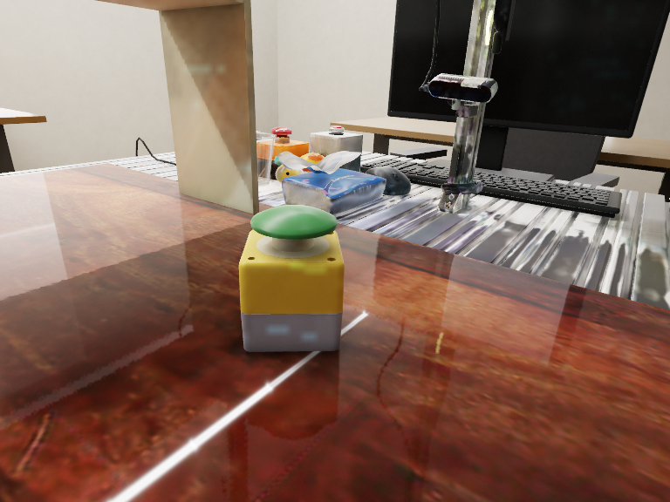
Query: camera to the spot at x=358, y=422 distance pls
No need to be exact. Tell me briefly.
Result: About 24 centimetres.
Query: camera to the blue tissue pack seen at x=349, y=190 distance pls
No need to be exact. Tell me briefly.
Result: About 61 centimetres.
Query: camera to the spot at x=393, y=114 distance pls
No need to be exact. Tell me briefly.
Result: About 98 centimetres.
